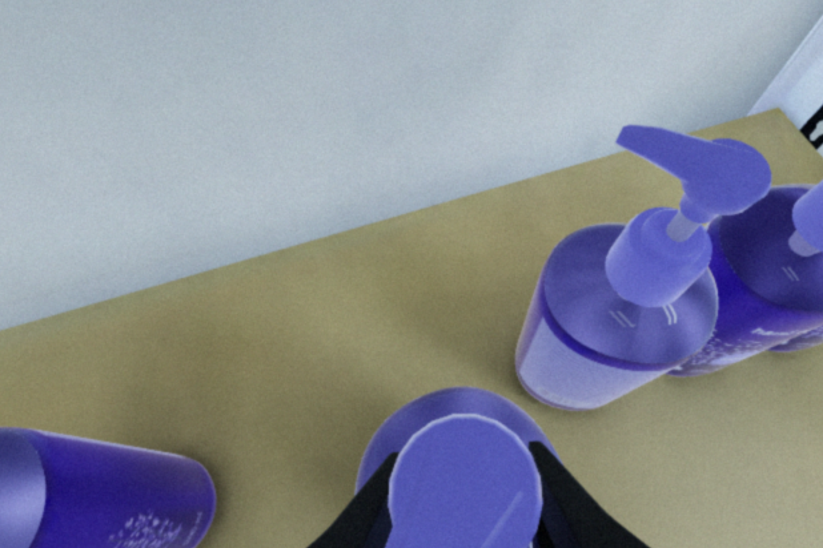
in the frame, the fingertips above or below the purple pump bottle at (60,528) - Above
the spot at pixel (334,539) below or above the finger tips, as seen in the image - Below
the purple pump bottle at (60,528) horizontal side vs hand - Left
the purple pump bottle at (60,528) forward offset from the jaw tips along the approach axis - 1 in
